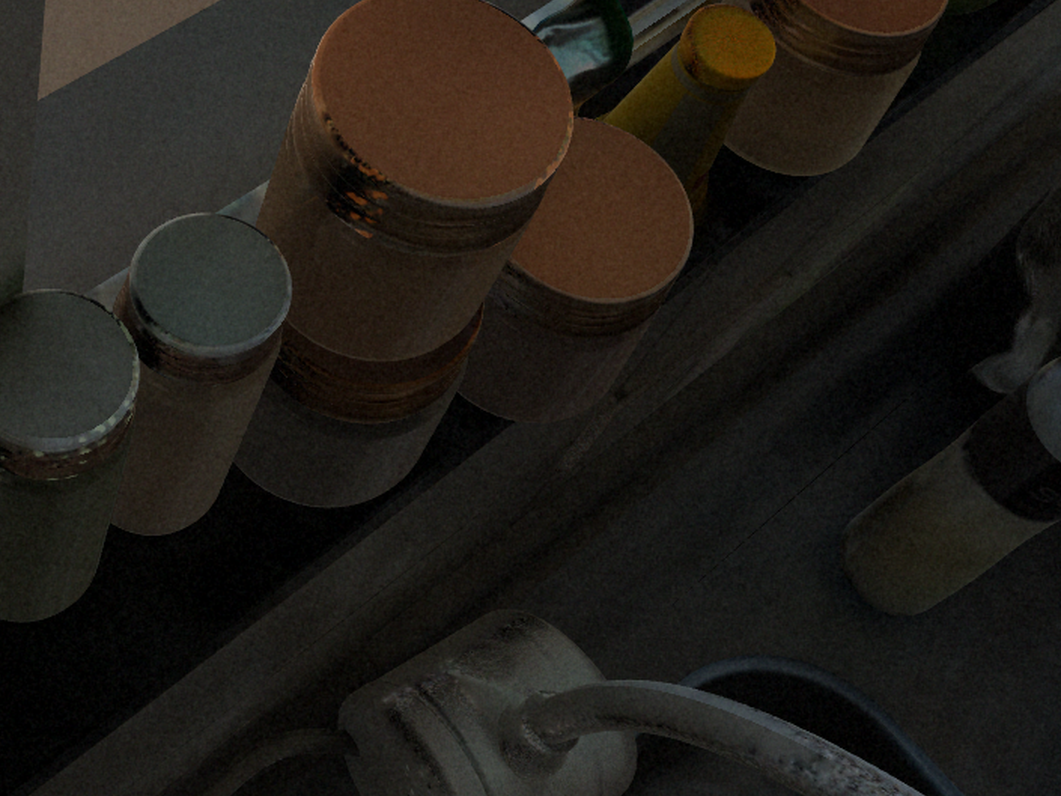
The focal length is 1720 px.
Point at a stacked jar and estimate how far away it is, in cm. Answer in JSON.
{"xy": [438, 215], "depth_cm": 38.8}
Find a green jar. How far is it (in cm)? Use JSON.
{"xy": [48, 543], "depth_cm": 42.8}
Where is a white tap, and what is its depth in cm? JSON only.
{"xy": [500, 723], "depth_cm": 67.2}
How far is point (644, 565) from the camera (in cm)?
90.7
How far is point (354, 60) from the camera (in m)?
0.396
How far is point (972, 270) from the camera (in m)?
1.023
